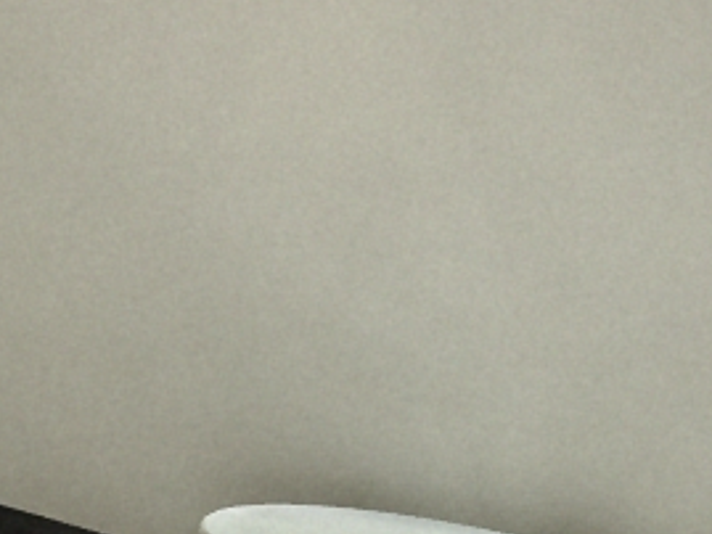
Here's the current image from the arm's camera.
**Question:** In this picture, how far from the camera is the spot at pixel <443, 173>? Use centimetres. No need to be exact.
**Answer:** 12 centimetres

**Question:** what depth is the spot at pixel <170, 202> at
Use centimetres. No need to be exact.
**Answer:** 12 centimetres

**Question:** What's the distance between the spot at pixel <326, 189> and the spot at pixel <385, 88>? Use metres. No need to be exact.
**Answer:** 0.02 metres

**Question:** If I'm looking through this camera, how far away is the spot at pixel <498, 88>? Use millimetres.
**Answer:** 122 millimetres

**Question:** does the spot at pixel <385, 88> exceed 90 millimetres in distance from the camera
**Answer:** yes

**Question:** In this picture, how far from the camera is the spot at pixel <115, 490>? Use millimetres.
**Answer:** 103 millimetres

